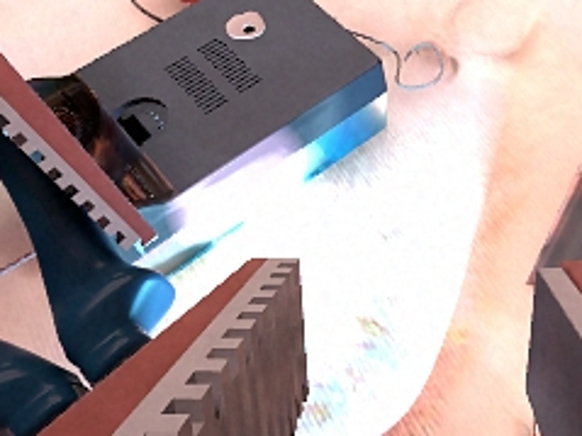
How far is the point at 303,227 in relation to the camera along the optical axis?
8.43 inches

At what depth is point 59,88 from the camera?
0.229 meters

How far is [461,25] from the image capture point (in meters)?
0.254

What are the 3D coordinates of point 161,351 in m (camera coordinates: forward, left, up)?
(0.048, 0.010, -0.012)

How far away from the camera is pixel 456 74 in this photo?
9.44 inches

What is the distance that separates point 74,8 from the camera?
306 millimetres

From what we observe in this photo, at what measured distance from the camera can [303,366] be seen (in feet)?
0.238

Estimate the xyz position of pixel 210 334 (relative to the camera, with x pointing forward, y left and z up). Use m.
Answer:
(0.050, 0.006, -0.011)

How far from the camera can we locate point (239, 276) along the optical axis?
0.220 ft

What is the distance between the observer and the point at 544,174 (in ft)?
0.671

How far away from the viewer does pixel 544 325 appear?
0.059 m

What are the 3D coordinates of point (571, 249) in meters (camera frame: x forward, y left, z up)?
(0.177, -0.099, -0.011)
